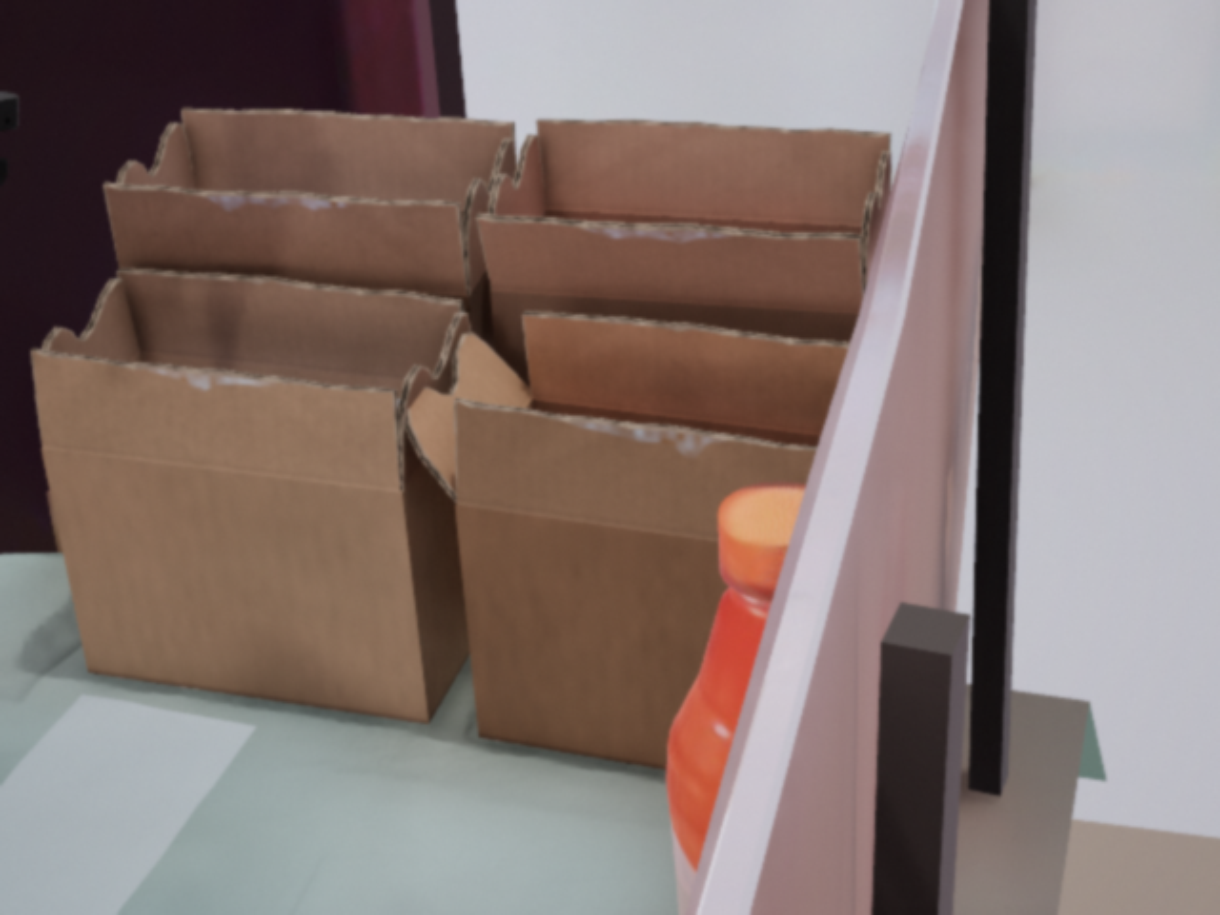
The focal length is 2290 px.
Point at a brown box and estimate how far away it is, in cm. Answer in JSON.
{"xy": [172, 441], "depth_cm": 114.2}
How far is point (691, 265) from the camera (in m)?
1.162
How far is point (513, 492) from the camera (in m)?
1.090
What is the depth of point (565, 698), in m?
1.144
